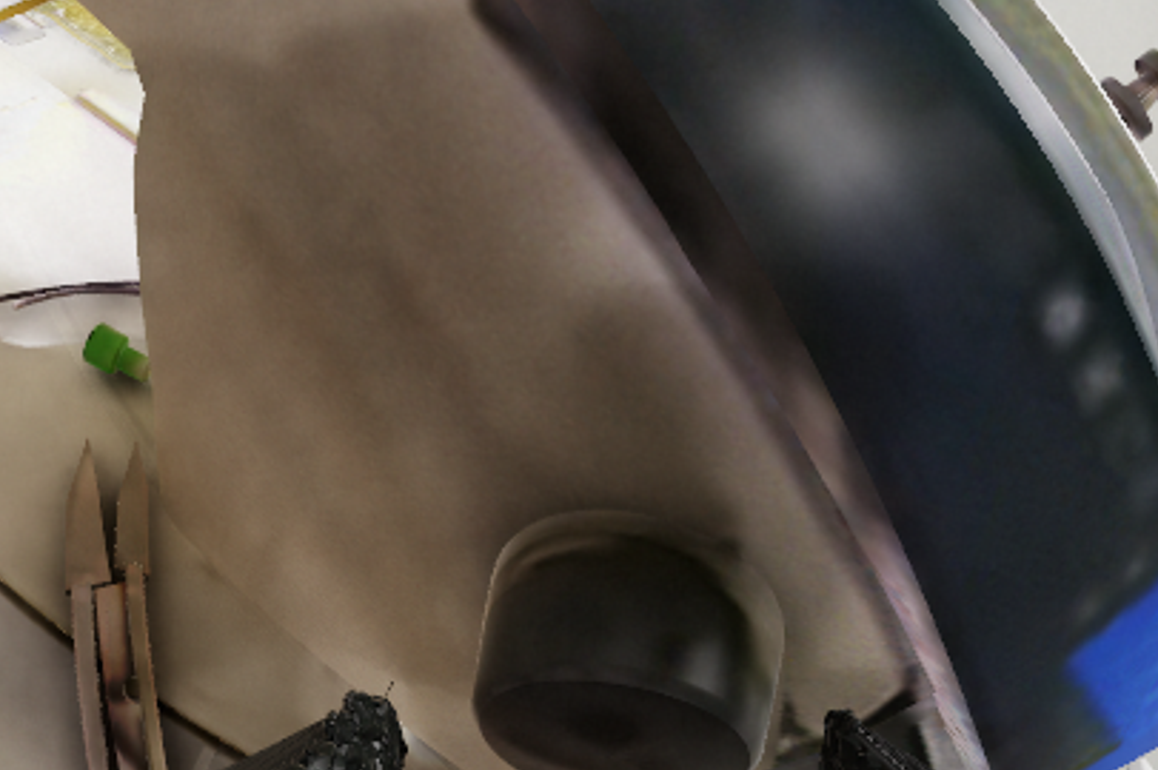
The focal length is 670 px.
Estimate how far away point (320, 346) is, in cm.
10.0
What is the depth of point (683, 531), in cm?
10.3
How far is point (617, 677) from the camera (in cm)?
8.7
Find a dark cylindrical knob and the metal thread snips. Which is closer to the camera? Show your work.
Dark cylindrical knob: at (606, 668), depth ≈ 8.7 cm
Metal thread snips: at (129, 702), depth ≈ 12.7 cm
Comparison: 8.7 < 12.7
Closer: dark cylindrical knob
